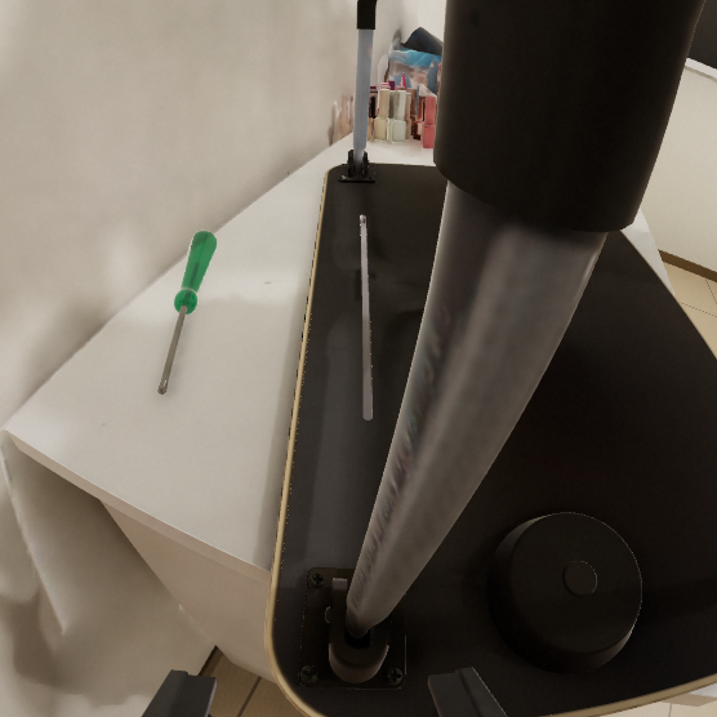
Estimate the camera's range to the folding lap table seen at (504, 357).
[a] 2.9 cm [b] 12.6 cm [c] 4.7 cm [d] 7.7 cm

c

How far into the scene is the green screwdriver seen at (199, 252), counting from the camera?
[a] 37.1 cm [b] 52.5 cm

a

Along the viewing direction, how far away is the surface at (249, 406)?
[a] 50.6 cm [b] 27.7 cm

b

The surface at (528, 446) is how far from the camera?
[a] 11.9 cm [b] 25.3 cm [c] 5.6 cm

b

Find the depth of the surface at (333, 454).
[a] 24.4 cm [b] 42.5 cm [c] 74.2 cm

a

